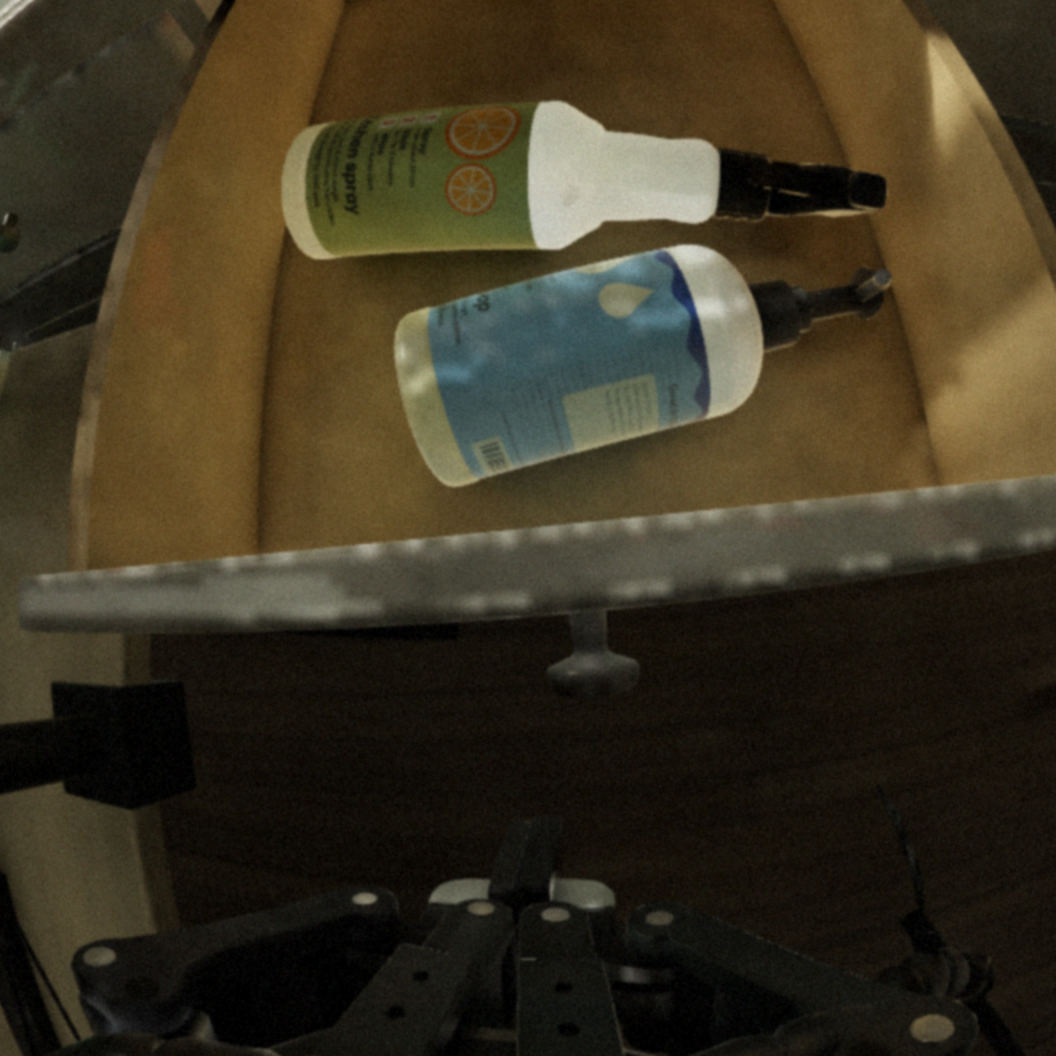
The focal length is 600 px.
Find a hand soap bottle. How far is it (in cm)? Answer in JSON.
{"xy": [620, 316], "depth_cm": 18.4}
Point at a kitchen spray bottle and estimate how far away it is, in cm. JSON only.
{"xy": [359, 189], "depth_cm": 20.8}
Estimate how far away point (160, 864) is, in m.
0.244
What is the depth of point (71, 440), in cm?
27.6
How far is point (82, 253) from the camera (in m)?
0.330
